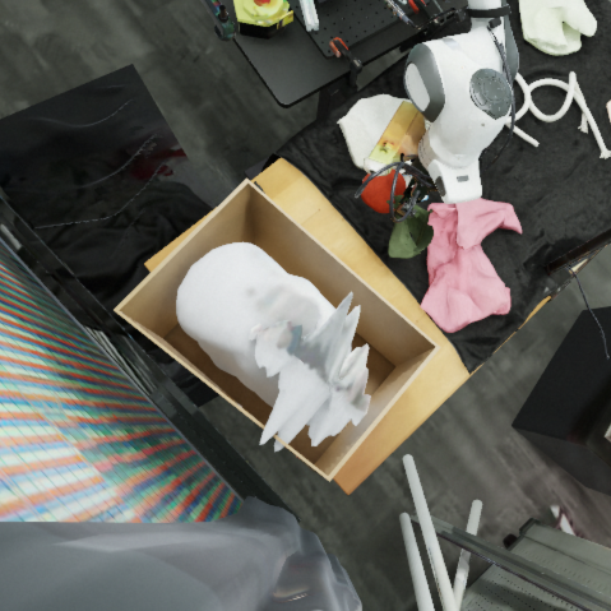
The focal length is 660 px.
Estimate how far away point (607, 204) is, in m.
1.458
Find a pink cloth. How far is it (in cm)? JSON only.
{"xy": [456, 242], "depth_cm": 132.8}
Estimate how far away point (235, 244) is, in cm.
99.6
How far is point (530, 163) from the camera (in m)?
1.438
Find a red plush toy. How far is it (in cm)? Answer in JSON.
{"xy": [416, 225], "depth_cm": 123.8}
